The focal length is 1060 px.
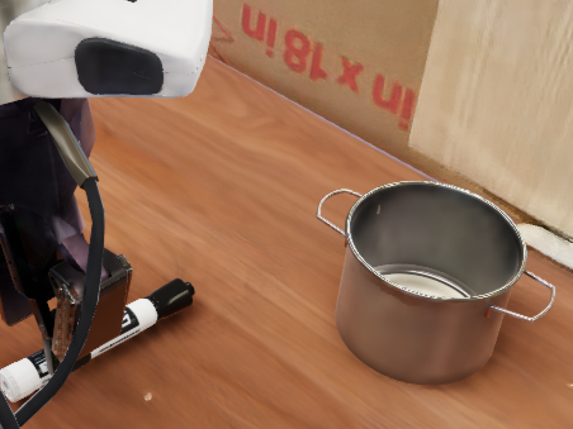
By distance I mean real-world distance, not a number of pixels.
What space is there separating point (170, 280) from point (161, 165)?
0.363ft

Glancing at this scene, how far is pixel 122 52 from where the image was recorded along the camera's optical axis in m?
0.373

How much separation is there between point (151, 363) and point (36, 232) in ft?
0.506

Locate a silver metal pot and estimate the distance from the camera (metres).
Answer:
(393, 306), 0.546 metres

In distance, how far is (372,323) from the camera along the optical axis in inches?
22.15

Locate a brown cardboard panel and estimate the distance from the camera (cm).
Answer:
(516, 70), 65.4 cm

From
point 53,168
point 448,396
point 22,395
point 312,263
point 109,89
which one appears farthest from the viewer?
point 312,263

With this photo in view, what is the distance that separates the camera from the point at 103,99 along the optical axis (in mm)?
755

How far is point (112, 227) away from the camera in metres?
0.651

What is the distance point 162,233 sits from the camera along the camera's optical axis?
0.651 metres

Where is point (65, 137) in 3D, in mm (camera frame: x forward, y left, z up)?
(391, 82, 29)

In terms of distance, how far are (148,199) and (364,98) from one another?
175mm

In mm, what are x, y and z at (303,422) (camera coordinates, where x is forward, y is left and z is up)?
(549, -9, -108)

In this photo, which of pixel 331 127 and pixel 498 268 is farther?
pixel 331 127

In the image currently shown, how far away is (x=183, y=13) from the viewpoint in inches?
15.32

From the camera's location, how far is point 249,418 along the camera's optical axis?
1.797 feet

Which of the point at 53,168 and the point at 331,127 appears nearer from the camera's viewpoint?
the point at 53,168

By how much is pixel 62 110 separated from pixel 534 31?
0.331m

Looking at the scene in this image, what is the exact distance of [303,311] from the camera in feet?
2.003
